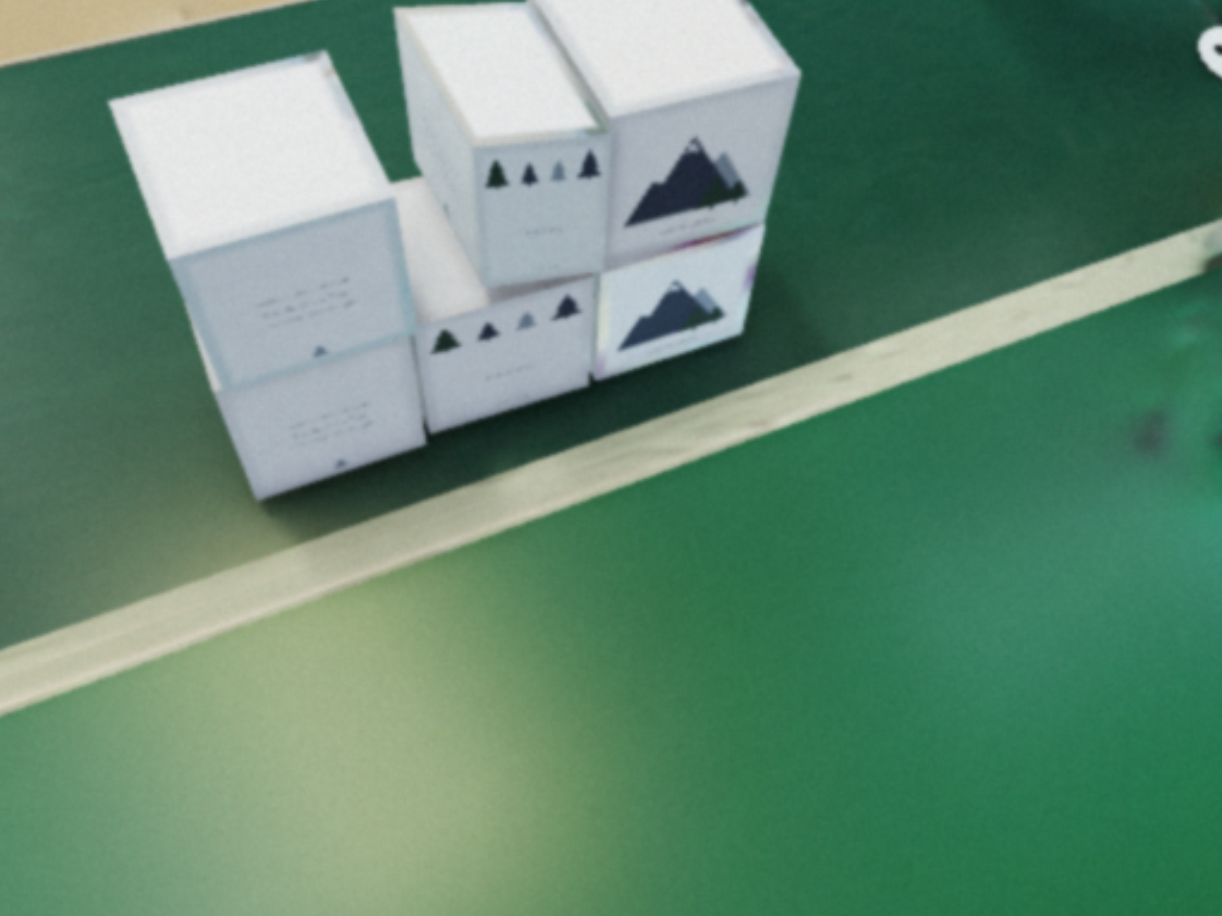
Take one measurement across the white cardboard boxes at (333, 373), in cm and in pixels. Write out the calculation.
Actual size ≈ 9.6 cm
Edge pixels: (222, 411), (410, 348)
Size in the image = √((410 - 222)² + (411 - 348)²) = 198 px
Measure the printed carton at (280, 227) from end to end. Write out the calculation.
Actual size ≈ 14.2 cm
Edge pixels: (224, 74), (329, 361)
Size in the image = √((329 - 224)² + (361 - 74)²) = 306 px
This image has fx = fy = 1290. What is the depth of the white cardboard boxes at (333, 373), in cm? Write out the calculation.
Distance from the camera = focal length · actual size / size in the image = 1290 · 9.6 / 198 = 62.5 cm
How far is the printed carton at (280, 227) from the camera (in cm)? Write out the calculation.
Distance from the camera = focal length · actual size / size in the image = 1290 · 14.2 / 306 = 59.9 cm
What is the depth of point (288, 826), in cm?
63.1
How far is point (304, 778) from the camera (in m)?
0.643
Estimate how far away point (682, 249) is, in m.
0.704
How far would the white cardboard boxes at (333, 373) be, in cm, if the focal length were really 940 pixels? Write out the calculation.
Distance from the camera = focal length · actual size / size in the image = 940 · 9.6 / 198 = 45.6 cm
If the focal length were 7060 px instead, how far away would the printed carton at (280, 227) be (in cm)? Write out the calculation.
Distance from the camera = focal length · actual size / size in the image = 7060 · 14.2 / 306 = 327.6 cm
